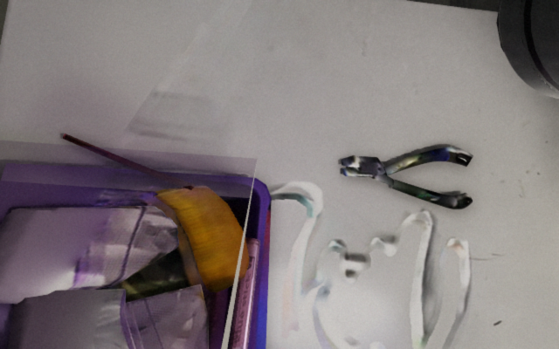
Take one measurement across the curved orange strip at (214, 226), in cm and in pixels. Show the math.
Real size ≈ 4.1 cm
Edges: (189, 241), (233, 216)
Size in the image = √((233 - 189)² + (241 - 216)²) = 51 px
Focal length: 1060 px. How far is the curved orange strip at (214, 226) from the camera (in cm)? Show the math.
Distance from the camera = focal length · real size / size in the image = 1060 · 4.1 / 51 = 85.2 cm
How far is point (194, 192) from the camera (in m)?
0.833
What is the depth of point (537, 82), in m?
0.439
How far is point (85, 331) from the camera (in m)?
0.783
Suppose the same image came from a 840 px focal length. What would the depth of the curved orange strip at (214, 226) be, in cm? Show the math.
Distance from the camera = focal length · real size / size in the image = 840 · 4.1 / 51 = 67.5 cm
